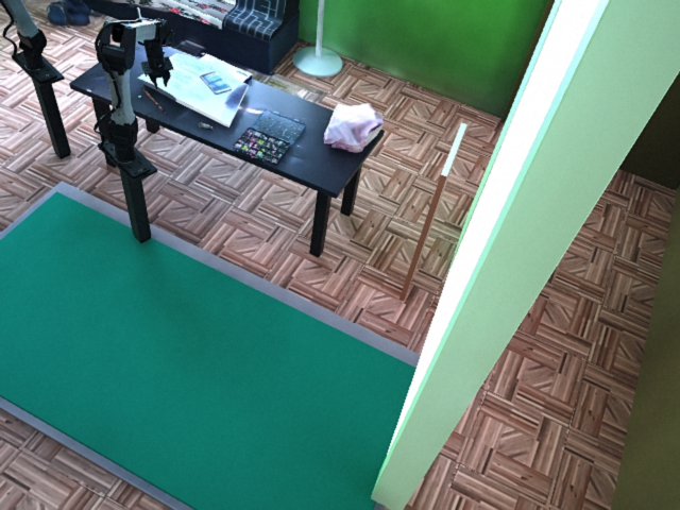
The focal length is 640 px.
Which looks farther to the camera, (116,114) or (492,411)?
(492,411)

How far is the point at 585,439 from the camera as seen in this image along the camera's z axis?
223.6 centimetres

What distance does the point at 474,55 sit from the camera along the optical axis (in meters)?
3.133

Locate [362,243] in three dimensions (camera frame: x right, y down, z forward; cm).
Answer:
(9.6, -4.7, 267.1)

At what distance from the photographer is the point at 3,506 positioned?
6.173 ft

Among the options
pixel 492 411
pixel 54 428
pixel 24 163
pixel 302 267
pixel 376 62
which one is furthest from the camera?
pixel 376 62

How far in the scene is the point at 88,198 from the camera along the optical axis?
8.633 ft

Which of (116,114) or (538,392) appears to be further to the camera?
(538,392)

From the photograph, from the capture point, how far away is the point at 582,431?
225.2 cm

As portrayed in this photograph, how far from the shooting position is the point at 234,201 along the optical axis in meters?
2.733

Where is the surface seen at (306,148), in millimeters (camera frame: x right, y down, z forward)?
(-123, -393, 2349)

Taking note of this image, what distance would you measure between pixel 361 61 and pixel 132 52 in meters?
1.752

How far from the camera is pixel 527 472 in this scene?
2136 mm

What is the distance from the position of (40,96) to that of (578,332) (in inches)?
90.98

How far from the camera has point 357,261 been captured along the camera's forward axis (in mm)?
2607

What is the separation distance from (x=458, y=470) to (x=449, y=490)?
0.076m

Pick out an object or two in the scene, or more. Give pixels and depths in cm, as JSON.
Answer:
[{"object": "bead organizer box", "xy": [266, 130], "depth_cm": 238.1}, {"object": "crumpled bag", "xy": [355, 132], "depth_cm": 229.5}, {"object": "standing fan", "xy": [308, 57], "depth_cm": 337.0}, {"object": "blue school book", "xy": [215, 63], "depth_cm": 256.3}, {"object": "open notebook", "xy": [217, 105], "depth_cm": 238.4}]

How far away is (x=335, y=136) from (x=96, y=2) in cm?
192.7
